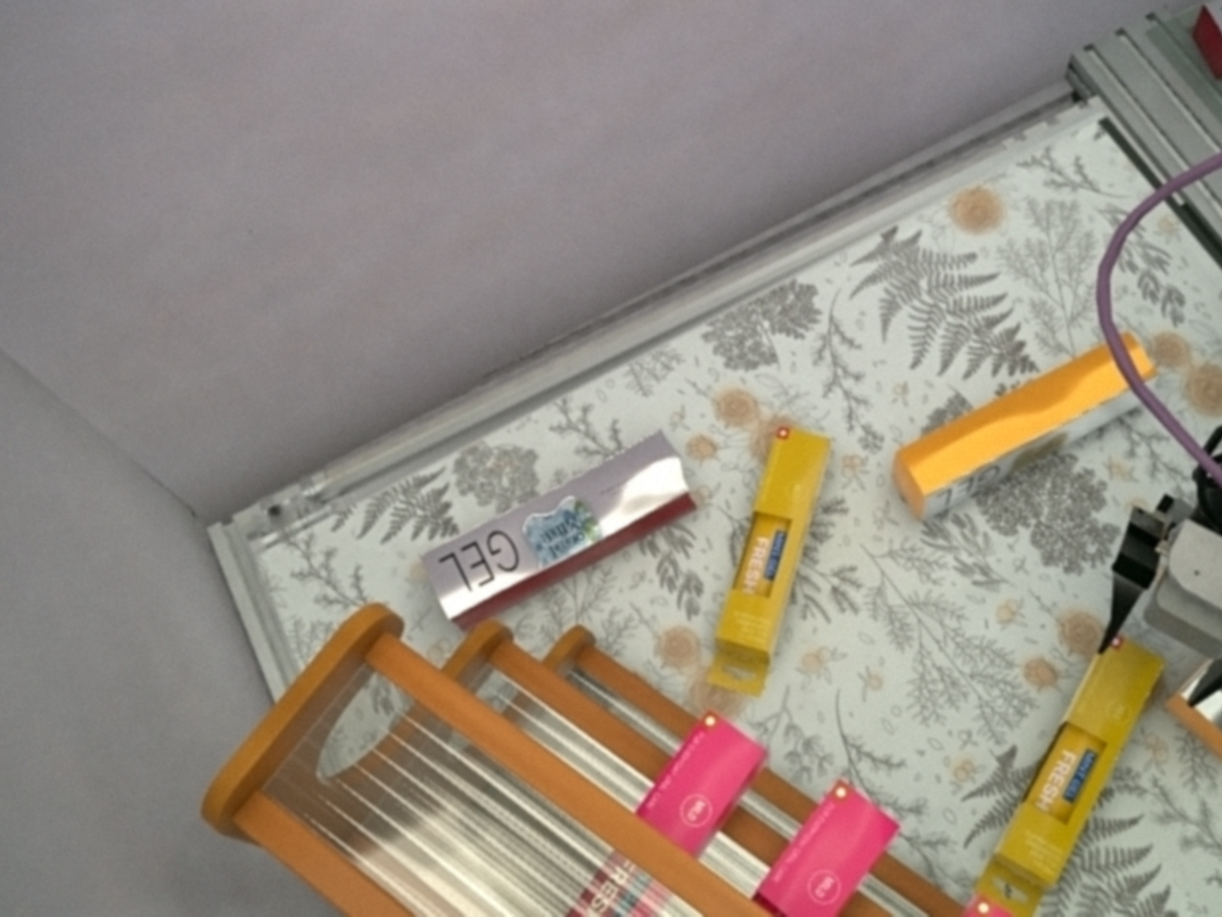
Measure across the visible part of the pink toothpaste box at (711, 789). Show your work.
True span: about 3.9 cm
Edges: (671, 761), (735, 807)
Apparent span = sqrt((735 - 671)^2 + (807 - 761)^2) = 79 px
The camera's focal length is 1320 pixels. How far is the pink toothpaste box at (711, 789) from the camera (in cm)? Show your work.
Depth = focal length * true span / apparent span = 1320 * 3.9 / 79 = 65.2 cm
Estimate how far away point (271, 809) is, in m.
0.55
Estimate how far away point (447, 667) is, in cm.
68.4
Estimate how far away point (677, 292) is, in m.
1.02
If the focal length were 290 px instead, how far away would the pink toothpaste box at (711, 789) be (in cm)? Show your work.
Depth = focal length * true span / apparent span = 290 * 3.9 / 79 = 14.3 cm
